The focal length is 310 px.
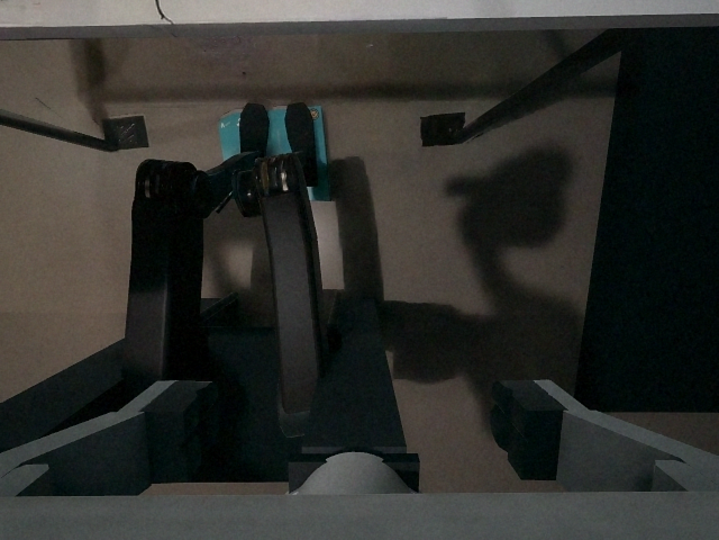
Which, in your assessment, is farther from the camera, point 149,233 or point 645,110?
point 645,110

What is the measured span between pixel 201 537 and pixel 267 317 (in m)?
1.192

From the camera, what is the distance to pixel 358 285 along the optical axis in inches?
45.36

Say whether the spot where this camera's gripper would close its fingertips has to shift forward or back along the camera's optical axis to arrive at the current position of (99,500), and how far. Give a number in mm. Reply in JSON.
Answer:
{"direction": "back", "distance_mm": 53}

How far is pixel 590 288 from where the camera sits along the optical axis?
116.1 centimetres

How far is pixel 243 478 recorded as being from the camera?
0.770 metres

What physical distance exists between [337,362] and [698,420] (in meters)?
1.598

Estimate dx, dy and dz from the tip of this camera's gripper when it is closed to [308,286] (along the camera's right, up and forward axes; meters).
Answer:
(-0.093, 0.008, 0.485)

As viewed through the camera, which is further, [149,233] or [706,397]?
[706,397]

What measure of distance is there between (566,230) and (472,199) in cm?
36.4

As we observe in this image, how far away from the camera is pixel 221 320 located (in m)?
1.014

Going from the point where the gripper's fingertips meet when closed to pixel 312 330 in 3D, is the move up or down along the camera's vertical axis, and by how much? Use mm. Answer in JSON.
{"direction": "down", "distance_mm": 74}

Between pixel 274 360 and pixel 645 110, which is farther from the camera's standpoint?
pixel 645 110

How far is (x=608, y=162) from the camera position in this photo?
108.5 cm

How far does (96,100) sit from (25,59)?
24.2cm

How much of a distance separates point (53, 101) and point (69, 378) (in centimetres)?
99.7

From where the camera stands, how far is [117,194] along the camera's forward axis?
1.085 meters

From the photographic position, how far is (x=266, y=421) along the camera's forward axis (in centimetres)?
74.5

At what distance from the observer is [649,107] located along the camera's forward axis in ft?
3.465

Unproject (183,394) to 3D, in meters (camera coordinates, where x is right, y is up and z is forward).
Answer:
(-0.043, -0.031, 0.077)

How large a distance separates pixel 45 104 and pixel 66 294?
0.645 m

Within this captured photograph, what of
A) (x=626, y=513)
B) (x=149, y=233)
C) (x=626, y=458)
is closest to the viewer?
(x=626, y=513)

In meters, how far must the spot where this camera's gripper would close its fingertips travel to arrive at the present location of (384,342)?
1.131

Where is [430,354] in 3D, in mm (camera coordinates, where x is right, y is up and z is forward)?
(274, -326, 1203)

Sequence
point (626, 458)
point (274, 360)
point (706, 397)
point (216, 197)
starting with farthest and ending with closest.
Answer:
1. point (706, 397)
2. point (274, 360)
3. point (216, 197)
4. point (626, 458)

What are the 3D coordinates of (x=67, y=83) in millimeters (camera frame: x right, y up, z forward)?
(-953, 608, 1024)

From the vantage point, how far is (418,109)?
1053 mm
